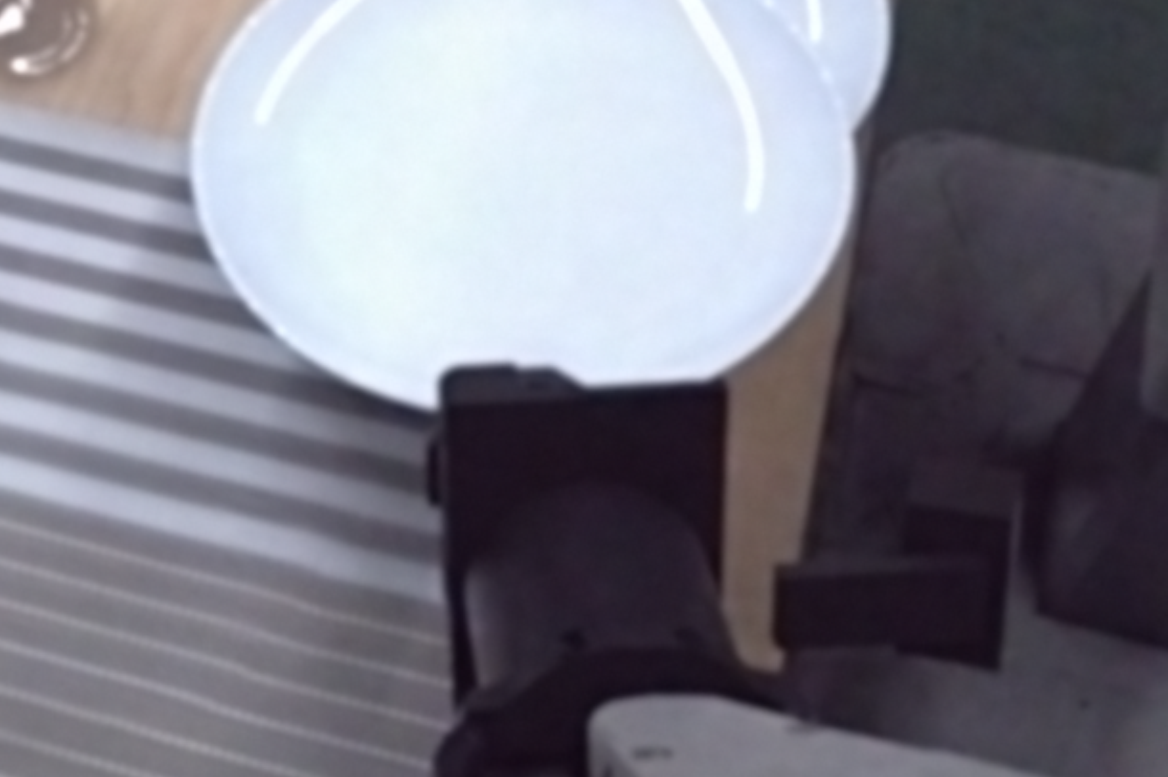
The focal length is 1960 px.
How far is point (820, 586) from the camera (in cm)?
44.7
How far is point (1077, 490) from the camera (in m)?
1.004
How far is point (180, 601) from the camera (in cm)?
60.8
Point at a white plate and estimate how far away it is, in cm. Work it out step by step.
Pixel: (502, 111)
Edges: (193, 192), (846, 114)
Size in the image = √((846 − 193)² + (192 − 114)²) = 658 px
Actual size ≈ 20.2 cm
Distance from the camera = focal length × actual size / size in the image = 1960 × 20.2 / 658 = 60.2 cm
